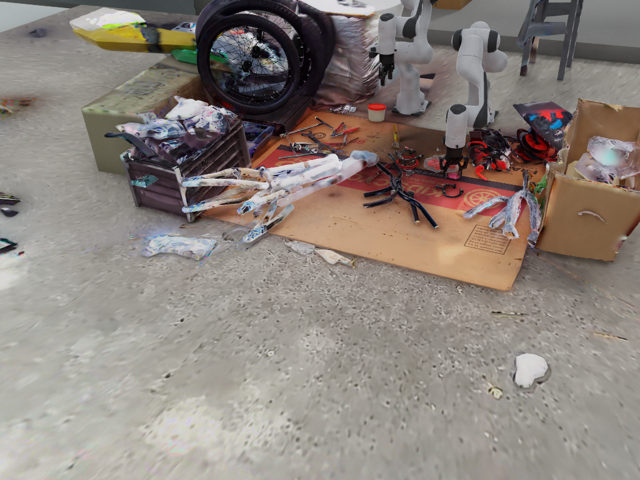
Question: Compare the depth of the grey stool at (534,24) and the spot at pixel (465,60). Which is farther?
Answer: the grey stool at (534,24)

Question: what is distance between the grey stool at (534,24) and the spot at pixel (559,55)
Report lengths in m.
Answer: 0.71 m

Question: Which has the lower depth value, the spot at pixel (562,197) or the spoked bicycle wheel at (223,99)?
Answer: the spot at pixel (562,197)

Question: What's the spatial distance between the spot at pixel (562,197) and the spoked bicycle wheel at (223,99) (m)?
Answer: 1.86 m

Question: Relative to the camera, is the spot at pixel (194,190) nearer than the spot at pixel (559,55)? Return a boolean.
Answer: true

Question: Tell me the distance between the camera and the spot at pixel (528,112). Report lengths in m.
Answer: 2.86 m

Question: Find the depth of the spot at pixel (619,159). Report lengths in m.
Answer: 2.35 m

